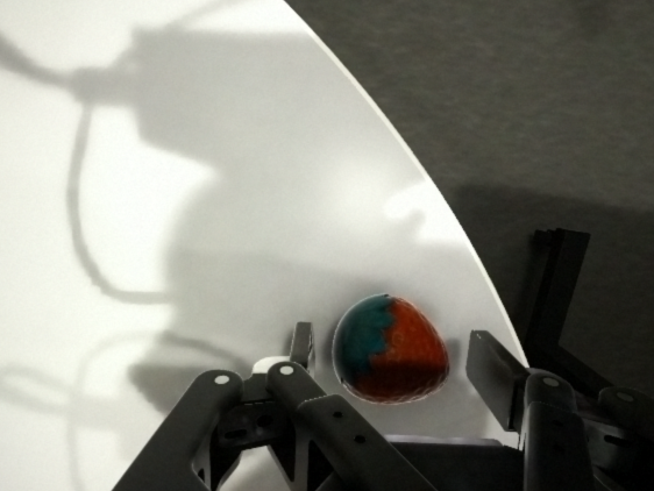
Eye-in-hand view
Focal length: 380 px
Prompt: how wide the red strawberry toy is?
A. 4.3 centimeters
B. 2.1 centimeters
C. 9.0 centimeters
D. 18.6 centimeters
Response: A.

Prompt: please estimate depth for the red strawberry toy
A. 13.8 centimeters
B. 20.3 centimeters
Response: A.

